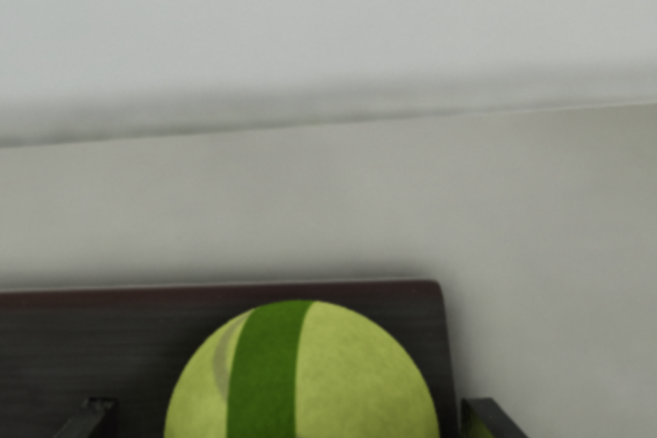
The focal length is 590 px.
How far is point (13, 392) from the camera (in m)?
0.171
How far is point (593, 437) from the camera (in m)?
0.174
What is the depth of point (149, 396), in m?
0.169
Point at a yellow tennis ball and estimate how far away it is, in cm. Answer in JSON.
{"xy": [278, 430], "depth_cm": 11.3}
